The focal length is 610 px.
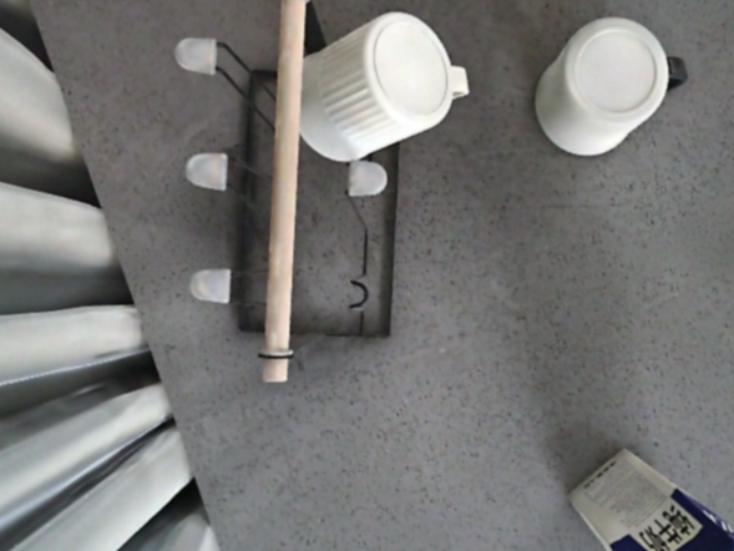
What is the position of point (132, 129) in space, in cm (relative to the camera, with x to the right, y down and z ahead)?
(-19.7, -12.5, 56.4)

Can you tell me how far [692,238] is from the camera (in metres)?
0.527

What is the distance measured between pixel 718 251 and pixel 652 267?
66 mm

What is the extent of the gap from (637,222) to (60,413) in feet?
1.711

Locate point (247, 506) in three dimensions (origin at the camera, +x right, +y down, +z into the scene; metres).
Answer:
(-0.103, 0.204, 0.550)

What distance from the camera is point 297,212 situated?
0.553 metres

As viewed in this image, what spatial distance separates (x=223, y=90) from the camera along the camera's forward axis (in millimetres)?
560

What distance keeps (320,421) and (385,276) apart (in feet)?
0.466

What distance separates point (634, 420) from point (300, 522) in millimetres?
317

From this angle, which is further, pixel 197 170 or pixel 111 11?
pixel 111 11

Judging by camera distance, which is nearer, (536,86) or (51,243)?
(51,243)

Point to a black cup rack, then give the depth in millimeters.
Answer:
(202, 172), 394 millimeters

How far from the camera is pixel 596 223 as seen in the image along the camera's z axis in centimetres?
53.4

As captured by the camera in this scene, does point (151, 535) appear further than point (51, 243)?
Yes

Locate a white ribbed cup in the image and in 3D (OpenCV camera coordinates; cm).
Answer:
[338, 119], at (-1.8, -10.6, 42.6)

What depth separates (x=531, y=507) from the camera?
53.2 centimetres

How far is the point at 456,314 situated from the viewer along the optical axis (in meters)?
0.541

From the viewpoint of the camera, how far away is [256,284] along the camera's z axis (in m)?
0.554

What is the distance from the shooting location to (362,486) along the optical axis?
0.544 metres
